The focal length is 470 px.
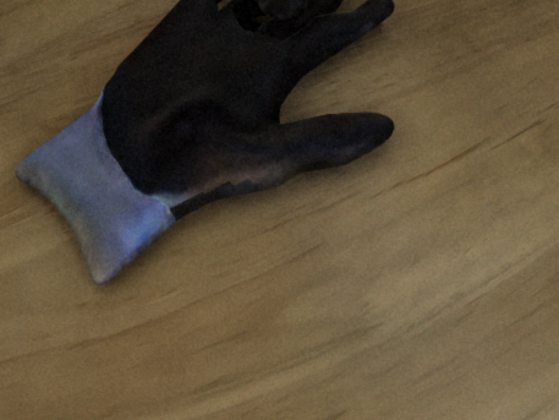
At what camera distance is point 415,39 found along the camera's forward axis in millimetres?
222

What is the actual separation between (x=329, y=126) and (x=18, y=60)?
175 millimetres

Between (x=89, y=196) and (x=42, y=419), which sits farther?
(x=89, y=196)

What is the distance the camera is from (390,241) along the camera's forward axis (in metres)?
0.176

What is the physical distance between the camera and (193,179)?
0.555ft

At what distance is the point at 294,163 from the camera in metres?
0.173

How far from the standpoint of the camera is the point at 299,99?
20.6 centimetres

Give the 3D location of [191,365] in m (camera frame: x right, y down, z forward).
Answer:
(-0.030, 0.055, 0.158)

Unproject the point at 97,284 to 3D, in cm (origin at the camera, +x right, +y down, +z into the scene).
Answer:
(-6.8, 3.0, 16.8)

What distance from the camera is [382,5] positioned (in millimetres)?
208

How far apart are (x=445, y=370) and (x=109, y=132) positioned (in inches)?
6.28

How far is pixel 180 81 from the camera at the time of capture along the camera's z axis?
191mm

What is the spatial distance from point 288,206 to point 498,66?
5.15 inches

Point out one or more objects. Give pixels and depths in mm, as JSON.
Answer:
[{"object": "black glove", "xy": [126, 185], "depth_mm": 174}]

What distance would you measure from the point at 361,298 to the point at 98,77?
0.160 meters

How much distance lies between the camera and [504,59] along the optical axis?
21.5 cm

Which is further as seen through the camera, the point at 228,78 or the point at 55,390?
the point at 228,78
